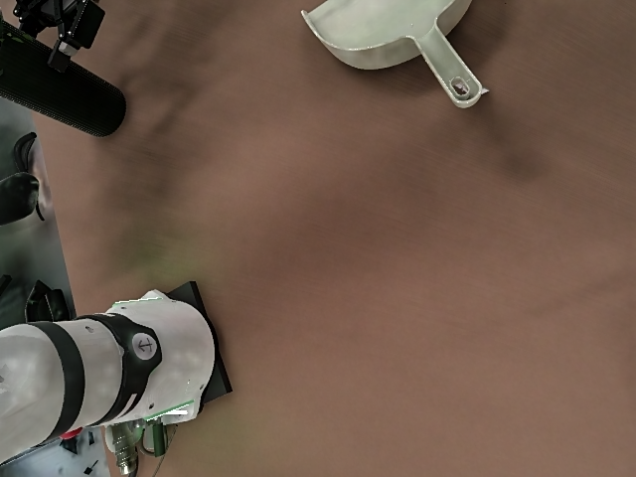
Q: Estimate how far from the lens pixel (266, 175) is. Use centimetres. Digits only.
A: 56.3
Q: Depth check: is pixel (547, 221) in front of the dustpan at (404, 31) from the camera's point of view? Return a boolean.
A: true
Q: What distance is pixel (51, 138) from the camera at in centimetres? Digits only.
A: 73.7
Q: Not the pixel distance, the real one: how far is pixel (111, 334) from the dustpan at (404, 31) in centimetres? Digits only.
A: 51.2
Q: How far away from the viewer does pixel (482, 362) sit in centimetres? Digits only.
A: 43.4
